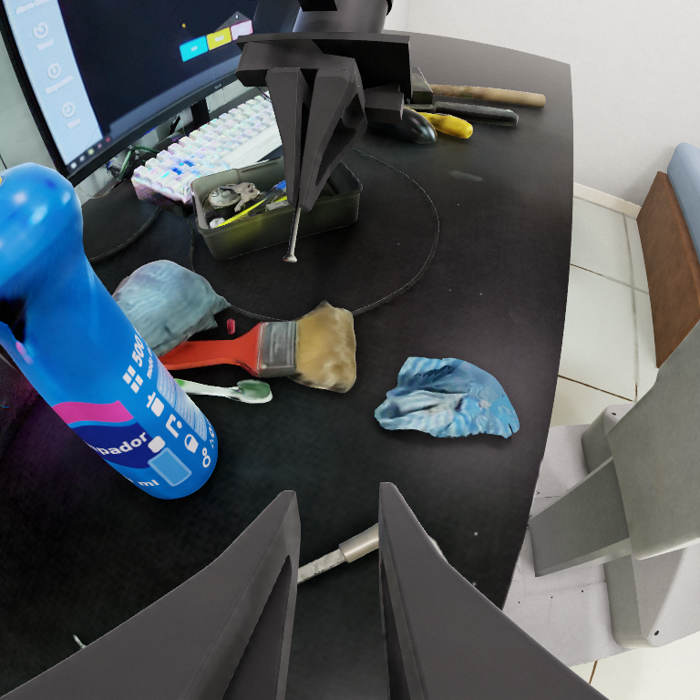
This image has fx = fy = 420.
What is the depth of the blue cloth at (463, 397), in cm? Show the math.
Actual size ≈ 8.6 cm
Edges: (385, 396), (508, 399)
Size in the image = √((508 − 385)² + (399 − 396)²) = 123 px
Distance from the camera = focal length × actual size ÷ size in the image = 420 × 8.6 ÷ 123 = 29.4 cm
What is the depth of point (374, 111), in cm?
23.6
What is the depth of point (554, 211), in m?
0.430
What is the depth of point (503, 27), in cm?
131.7
